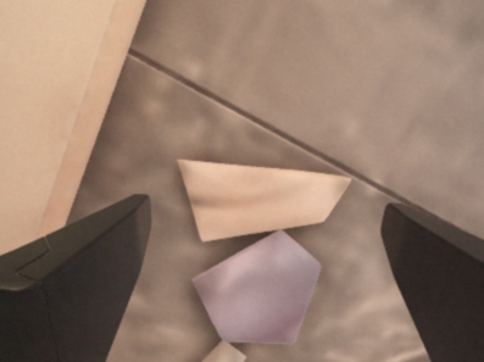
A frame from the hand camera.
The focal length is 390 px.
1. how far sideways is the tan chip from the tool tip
Left: 0.4 inches
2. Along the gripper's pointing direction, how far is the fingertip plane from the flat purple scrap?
0.6 inches
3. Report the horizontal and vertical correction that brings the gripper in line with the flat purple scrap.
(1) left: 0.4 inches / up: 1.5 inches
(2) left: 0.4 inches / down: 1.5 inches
2
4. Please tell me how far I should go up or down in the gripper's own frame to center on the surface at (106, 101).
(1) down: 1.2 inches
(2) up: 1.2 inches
2
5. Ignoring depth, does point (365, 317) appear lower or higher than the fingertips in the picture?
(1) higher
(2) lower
2
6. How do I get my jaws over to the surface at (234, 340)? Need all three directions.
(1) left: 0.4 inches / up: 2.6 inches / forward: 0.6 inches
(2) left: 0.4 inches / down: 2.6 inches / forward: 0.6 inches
2
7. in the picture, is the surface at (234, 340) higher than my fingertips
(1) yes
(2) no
2
